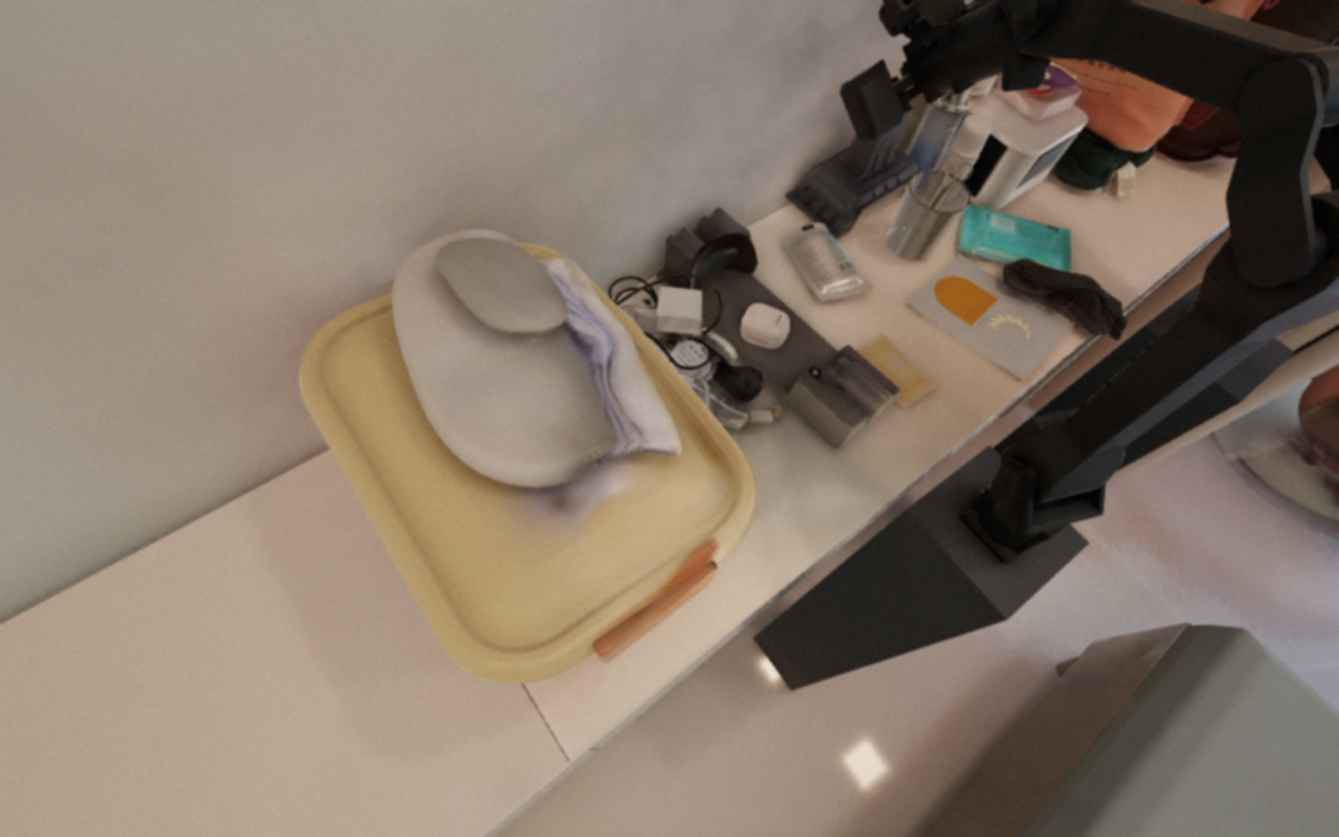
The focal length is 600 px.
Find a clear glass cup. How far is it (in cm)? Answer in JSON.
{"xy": [908, 233], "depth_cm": 78.1}
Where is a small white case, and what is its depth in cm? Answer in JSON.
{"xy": [762, 324], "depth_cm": 72.0}
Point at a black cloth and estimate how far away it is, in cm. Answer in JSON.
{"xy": [1070, 292], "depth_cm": 77.0}
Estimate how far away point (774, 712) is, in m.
1.348
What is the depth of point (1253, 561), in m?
1.600
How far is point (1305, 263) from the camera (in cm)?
31.3
